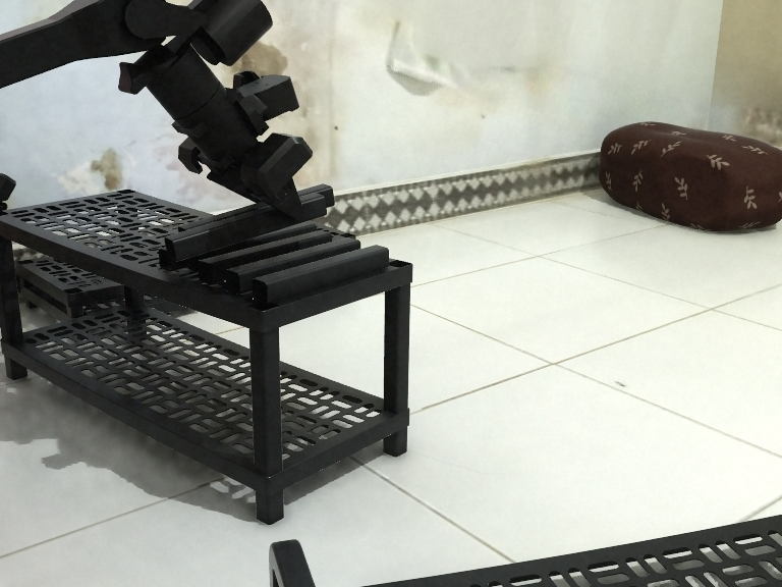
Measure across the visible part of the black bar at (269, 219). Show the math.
Real size ≈ 17.0 cm
Endpoints: (167, 250), (325, 203)
Size in the image = √((325 - 167)² + (250 - 203)²) = 165 px
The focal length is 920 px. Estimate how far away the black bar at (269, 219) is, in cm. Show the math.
Depth = focal length × real size / size in the image = 920 × 17.0 / 165 = 94.8 cm
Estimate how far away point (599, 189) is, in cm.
251.6
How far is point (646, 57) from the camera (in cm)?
252.1
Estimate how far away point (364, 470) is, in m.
1.039
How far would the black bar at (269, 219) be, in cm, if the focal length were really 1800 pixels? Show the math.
Depth = focal length × real size / size in the image = 1800 × 17.0 / 165 = 185.5 cm
